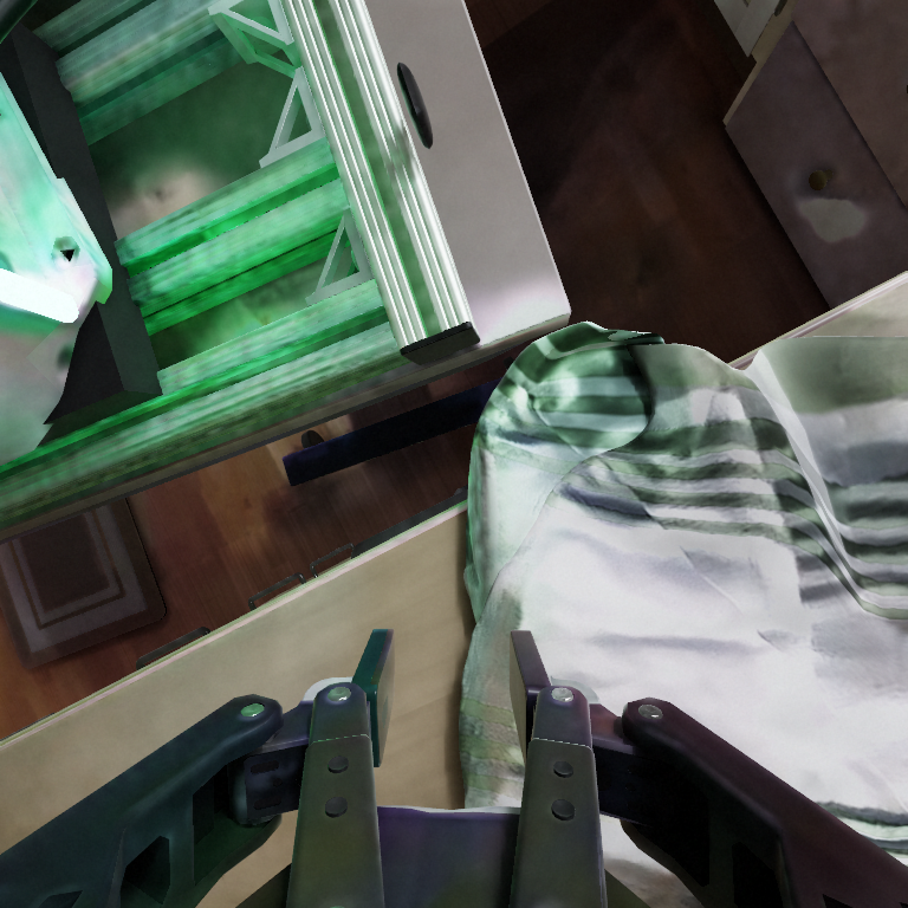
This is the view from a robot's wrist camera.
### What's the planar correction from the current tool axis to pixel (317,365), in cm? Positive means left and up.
(6.9, 10.8)

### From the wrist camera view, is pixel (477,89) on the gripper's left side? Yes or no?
No

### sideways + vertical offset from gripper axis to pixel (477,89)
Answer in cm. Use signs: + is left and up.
(-1.3, 26.1)

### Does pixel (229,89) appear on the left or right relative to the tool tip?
left

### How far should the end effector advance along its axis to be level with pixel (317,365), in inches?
3.5

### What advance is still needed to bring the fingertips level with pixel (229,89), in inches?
5.5

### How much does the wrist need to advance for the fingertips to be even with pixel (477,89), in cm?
11.3

